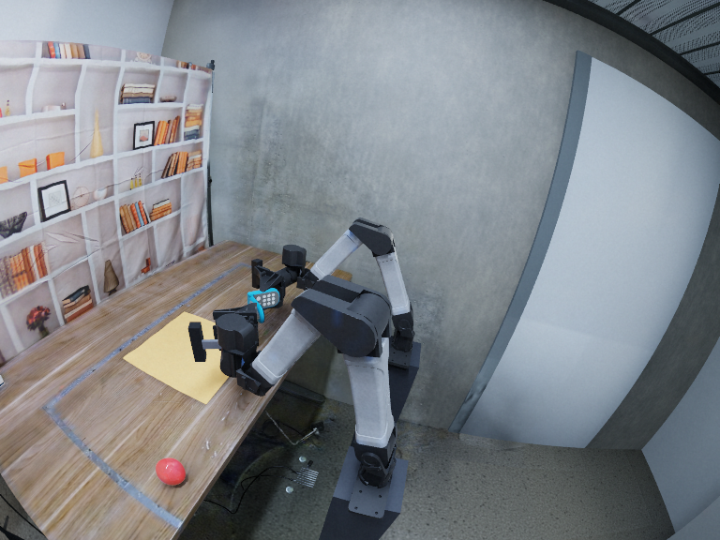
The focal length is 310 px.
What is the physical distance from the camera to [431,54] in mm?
1090

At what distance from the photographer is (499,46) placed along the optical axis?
1005 mm

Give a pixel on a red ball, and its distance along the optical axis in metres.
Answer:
(169, 473), 0.410 metres

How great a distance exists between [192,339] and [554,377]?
1740 mm

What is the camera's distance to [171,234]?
1.186m

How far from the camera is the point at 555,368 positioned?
143.0cm

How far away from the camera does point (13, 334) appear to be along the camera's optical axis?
0.481 meters

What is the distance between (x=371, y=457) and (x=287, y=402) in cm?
141.9

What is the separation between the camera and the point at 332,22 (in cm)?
111.2

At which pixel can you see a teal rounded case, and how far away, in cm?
(269, 298), 80.8 cm

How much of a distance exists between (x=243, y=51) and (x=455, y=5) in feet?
3.400

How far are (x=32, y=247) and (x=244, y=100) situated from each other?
117.2 cm

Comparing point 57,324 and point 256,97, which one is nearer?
point 57,324

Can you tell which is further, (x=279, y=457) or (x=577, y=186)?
(x=279, y=457)

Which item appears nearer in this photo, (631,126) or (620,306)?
(631,126)

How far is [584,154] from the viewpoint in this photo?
105.3 cm

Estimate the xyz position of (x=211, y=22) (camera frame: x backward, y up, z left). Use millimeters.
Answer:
(-1196, 1346, 810)

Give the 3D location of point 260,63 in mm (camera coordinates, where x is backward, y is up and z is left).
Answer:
(-1247, 1010, 488)

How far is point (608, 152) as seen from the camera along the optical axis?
3.331 ft
